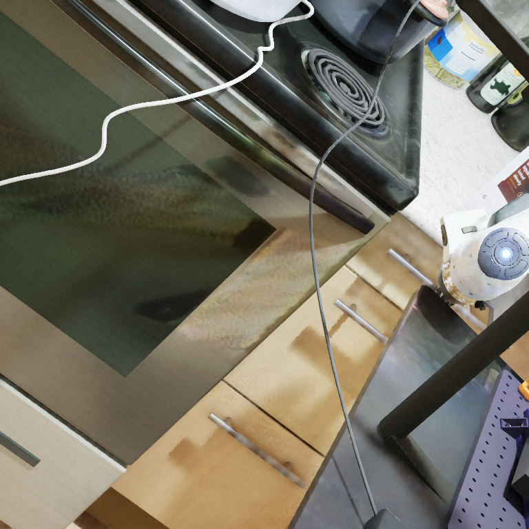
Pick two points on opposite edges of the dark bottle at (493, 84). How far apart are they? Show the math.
True span ≈ 6.2 cm
Opposite edges: (482, 72), (506, 99)
Span in pixels = √((506 - 482)² + (99 - 72)²) = 36 px
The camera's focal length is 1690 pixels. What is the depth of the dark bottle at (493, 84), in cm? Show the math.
Depth = focal length · true span / span in pixels = 1690 · 6.2 / 36 = 291.1 cm
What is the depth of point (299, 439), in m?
2.74
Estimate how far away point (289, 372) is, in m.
2.67
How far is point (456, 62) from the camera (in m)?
2.90
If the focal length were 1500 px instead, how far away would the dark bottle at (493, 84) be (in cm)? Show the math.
Depth = focal length · true span / span in pixels = 1500 · 6.2 / 36 = 258.3 cm
